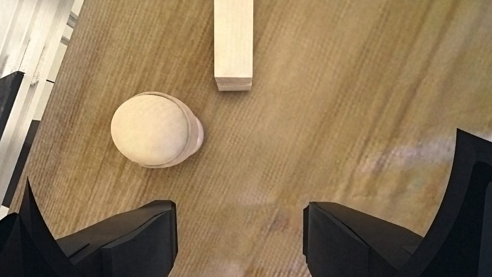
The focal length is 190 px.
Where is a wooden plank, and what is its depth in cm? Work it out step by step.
Pixel: (231, 67)
Endpoints: (214, 41), (253, 41)
Span in pixels = 253 − 214 = 39 px
Actual span ≈ 2.9 cm
Distance from the camera = focal length × actual span ÷ span in pixels = 190 × 2.9 ÷ 39 = 14.1 cm
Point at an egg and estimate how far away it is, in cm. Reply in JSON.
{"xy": [154, 120], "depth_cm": 9.7}
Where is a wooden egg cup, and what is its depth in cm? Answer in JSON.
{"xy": [195, 126], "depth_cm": 12.5}
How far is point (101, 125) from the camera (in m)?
0.174
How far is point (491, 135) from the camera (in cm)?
17.6
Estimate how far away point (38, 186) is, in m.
0.177
